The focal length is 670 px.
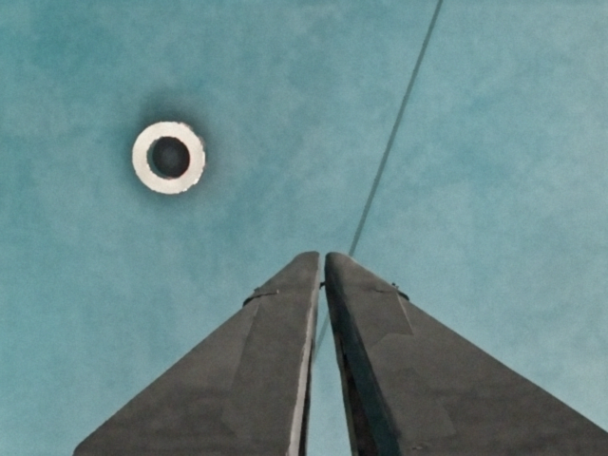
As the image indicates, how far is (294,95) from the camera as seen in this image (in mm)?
239

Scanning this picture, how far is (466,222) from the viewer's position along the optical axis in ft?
0.813

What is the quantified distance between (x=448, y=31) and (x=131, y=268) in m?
0.144

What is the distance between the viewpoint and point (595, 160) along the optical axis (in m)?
0.244

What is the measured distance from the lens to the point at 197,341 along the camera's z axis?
10.02 inches

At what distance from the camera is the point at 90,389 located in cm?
25.7

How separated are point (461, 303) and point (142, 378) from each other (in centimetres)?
12.5

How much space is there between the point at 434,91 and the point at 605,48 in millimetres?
62

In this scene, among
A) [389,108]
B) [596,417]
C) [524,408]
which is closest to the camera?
[524,408]

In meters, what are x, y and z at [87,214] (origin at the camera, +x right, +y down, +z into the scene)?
(-0.079, -0.005, 0.246)

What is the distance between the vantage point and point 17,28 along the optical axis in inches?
9.23

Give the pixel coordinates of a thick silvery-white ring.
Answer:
[146, 162]

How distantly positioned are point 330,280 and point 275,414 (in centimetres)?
5.9

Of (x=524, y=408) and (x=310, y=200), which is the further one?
(x=310, y=200)

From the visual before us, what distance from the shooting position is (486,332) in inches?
10.04

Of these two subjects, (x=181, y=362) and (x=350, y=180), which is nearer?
(x=181, y=362)

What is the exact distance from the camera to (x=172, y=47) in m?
0.236

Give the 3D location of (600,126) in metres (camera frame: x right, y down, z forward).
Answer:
(0.108, -0.037, 0.242)
